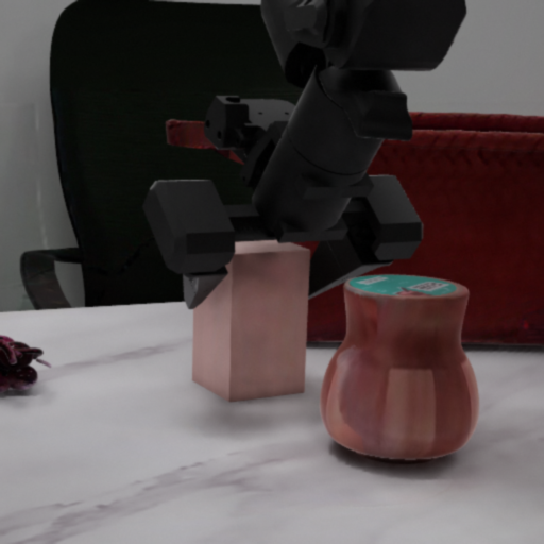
The dark purple grapes at x=13, y=353 is how far from the camera? No need to be exact. Say it as you would aloud.
Answer:
thirty-two inches
depth of the spot at x=53, y=90
No need to be exact. Say it as you would aloud.
Answer:
sixty-six inches
How far is the terracotta-pink container at x=406, y=361 from where the picture was taken? No need to be exact. Say it as you would aloud.
Answer:
twenty-eight inches
From this vantage point, how far off is the spot at x=13, y=478? No need to be exact. Say it as you would aloud.
Answer:
twenty-seven inches
